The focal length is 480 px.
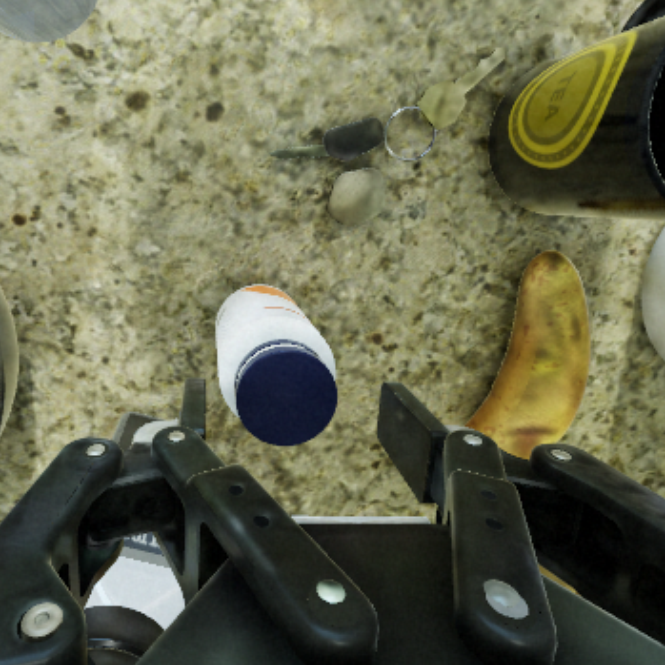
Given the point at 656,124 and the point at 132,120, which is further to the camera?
the point at 656,124

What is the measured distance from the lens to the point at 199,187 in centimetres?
24.7

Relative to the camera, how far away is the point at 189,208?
24.8 centimetres

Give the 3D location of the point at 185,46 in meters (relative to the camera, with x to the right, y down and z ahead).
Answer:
(-0.078, -0.151, 0.224)

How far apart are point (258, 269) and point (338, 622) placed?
8.62 inches

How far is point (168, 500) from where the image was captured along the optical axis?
11.1 centimetres

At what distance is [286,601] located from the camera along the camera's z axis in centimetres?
7.0

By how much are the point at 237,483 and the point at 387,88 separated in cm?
23.8

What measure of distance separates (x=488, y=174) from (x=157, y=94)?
19.0cm

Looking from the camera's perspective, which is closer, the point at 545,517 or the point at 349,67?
the point at 545,517

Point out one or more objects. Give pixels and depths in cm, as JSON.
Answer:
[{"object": "banana", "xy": [553, 357], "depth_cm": 29.6}, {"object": "white bottle", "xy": [263, 324], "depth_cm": 19.4}]

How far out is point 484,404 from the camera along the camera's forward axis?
12.72 inches

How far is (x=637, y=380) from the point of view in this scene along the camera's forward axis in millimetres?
354

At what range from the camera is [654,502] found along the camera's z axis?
0.388 ft

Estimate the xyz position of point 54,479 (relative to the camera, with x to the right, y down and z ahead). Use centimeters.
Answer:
(-5.8, 3.0, 9.0)

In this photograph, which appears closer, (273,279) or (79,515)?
(79,515)

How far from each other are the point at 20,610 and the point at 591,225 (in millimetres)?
331

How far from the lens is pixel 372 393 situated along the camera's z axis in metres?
0.310
